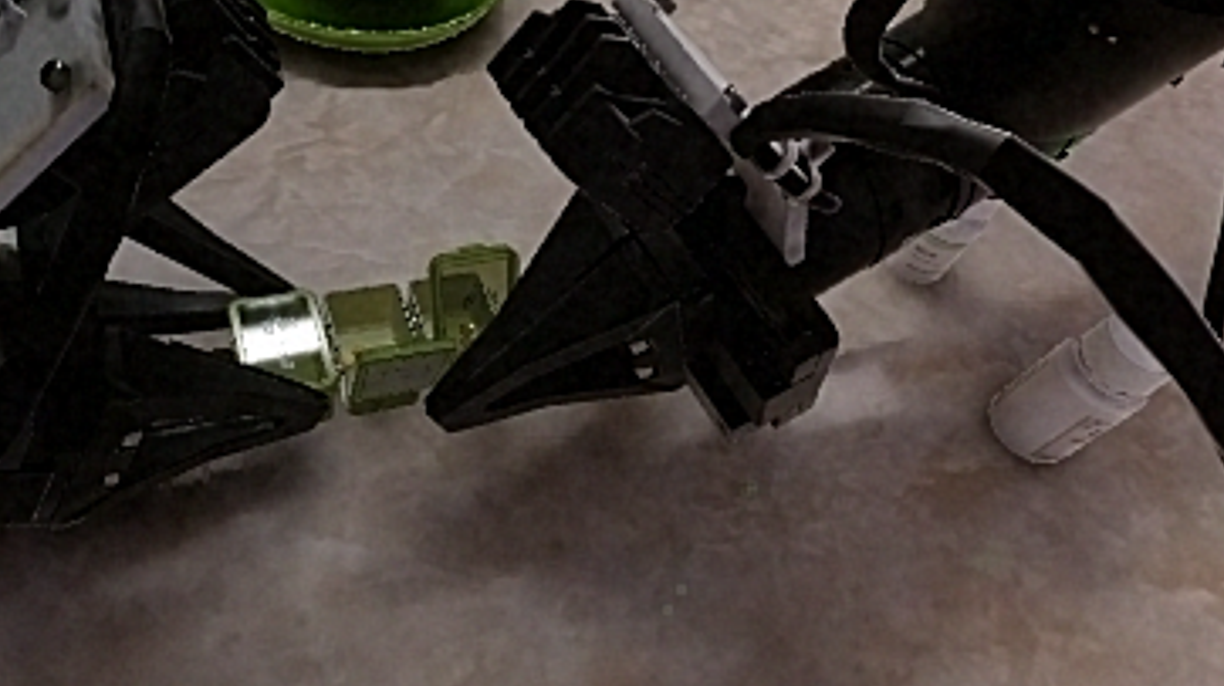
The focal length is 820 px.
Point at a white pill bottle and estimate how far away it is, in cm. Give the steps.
Pixel: (1056, 407)
Edges: (1009, 449), (1097, 378)
Size in the image = sqrt((1097 - 1009)**2 + (449 - 378)**2) = 113 px
Physical size ~ 4.1 cm
Distance = focal length * physical size / size in the image = 820 * 4.1 / 113 = 29.8 cm
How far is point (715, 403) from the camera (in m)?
0.248
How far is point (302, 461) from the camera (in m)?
0.270
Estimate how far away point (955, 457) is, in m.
0.319
